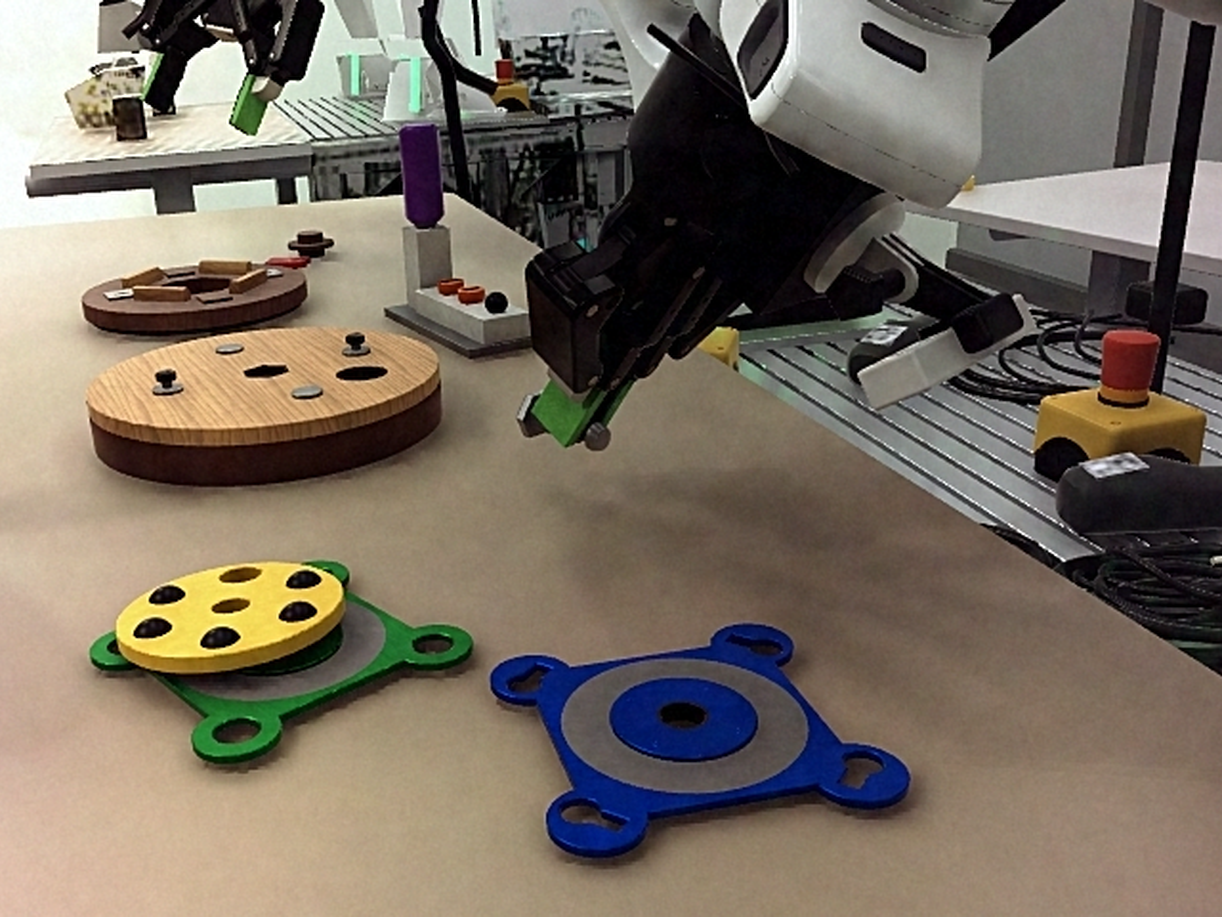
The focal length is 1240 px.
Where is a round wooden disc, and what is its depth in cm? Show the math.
Pixel: (188, 425)
Opposite edges: (90, 424), (440, 389)
Size in the image = √((440 - 90)² + (424 - 389)²) = 352 px
Actual size ≈ 16.6 cm
Depth = focal length · actual size / size in the image = 1240 · 16.6 / 352 = 58.5 cm
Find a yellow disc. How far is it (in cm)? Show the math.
Pixel: (178, 623)
Opposite edges: (116, 640), (343, 595)
Size in the image = √((343 - 116)² + (640 - 595)²) = 231 px
Actual size ≈ 7.3 cm
Depth = focal length · actual size / size in the image = 1240 · 7.3 / 231 = 39.2 cm
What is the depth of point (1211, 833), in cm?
30.6
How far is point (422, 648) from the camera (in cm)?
41.1
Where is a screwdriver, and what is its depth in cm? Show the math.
Pixel: (419, 155)
Opposite edges: (418, 124), (426, 228)
Size in the image = √((426 - 418)² + (228 - 124)²) = 104 px
Actual size ≈ 6.6 cm
Depth = focal length · actual size / size in the image = 1240 · 6.6 / 104 = 78.7 cm
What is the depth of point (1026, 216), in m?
1.616
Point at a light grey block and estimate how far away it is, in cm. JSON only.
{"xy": [480, 333], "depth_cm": 73.9}
